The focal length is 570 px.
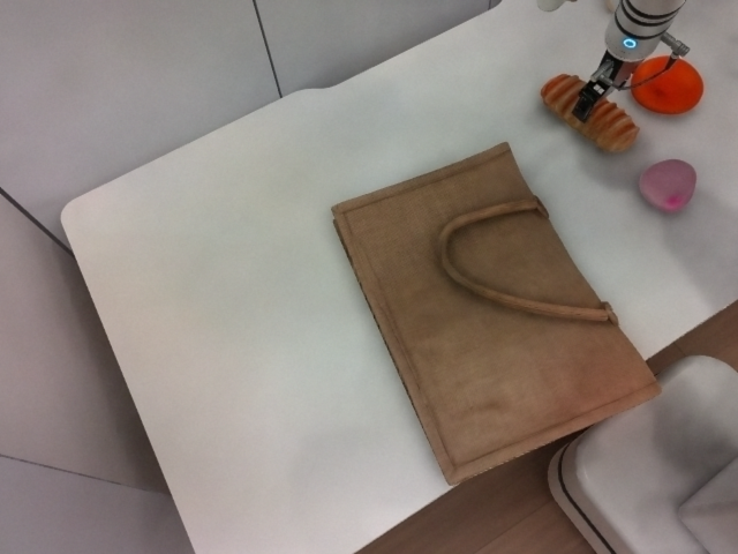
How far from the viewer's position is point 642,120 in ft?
2.659

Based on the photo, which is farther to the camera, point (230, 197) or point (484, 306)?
point (230, 197)

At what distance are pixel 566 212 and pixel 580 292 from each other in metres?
0.128

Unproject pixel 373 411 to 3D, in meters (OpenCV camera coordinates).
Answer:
(0.005, 0.156, 0.654)

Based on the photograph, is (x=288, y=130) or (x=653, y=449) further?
(x=653, y=449)

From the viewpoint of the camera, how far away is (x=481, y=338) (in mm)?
667

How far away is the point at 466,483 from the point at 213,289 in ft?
2.786

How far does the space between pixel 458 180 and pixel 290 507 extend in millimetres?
450

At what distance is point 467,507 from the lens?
1.285 m

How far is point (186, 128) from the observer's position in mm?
828

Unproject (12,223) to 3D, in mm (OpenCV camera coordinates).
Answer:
(-464, -70, 735)

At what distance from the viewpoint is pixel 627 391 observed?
0.614 meters

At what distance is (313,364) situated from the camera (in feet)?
2.243

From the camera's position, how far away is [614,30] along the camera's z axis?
59.4 cm

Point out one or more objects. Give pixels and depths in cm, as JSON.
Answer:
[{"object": "pink round fruit", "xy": [680, 179], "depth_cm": 70.2}, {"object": "brown handbag", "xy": [499, 338], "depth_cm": 66.4}]

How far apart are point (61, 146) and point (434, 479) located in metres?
0.630

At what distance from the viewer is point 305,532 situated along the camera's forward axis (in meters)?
0.603

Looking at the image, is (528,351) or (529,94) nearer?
(528,351)
